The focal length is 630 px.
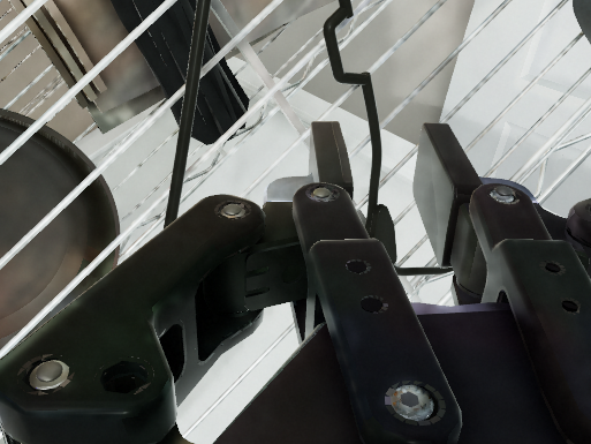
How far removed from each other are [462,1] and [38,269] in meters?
1.450

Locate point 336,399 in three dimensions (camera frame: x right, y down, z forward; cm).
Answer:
(0.5, 2.3, 8.3)

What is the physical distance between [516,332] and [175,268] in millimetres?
54

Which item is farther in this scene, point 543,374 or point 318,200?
point 318,200

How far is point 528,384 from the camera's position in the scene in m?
0.087

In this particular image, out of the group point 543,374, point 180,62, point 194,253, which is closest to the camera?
point 543,374

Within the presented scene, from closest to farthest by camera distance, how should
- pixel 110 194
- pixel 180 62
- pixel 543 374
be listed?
1. pixel 543 374
2. pixel 180 62
3. pixel 110 194

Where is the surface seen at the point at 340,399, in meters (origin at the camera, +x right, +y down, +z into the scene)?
(0.006, 0.023, 0.083)

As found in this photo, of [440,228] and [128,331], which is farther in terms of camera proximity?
[440,228]

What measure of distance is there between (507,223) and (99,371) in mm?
77

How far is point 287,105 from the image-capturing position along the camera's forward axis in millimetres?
291

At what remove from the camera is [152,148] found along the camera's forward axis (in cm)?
117.2

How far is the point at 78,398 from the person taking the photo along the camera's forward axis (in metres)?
0.079

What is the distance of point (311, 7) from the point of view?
1.973 feet

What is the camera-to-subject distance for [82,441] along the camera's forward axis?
0.080 metres

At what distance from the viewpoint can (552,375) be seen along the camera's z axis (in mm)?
83

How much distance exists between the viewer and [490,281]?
112 millimetres

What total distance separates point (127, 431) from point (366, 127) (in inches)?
36.37

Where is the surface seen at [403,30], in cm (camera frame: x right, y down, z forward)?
(27.6, -48.7, 162.6)

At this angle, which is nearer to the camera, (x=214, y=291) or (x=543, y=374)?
(x=543, y=374)

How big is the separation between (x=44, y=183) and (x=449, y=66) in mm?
1441

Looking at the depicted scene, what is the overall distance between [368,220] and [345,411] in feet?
0.885

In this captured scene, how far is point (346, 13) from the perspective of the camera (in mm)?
277
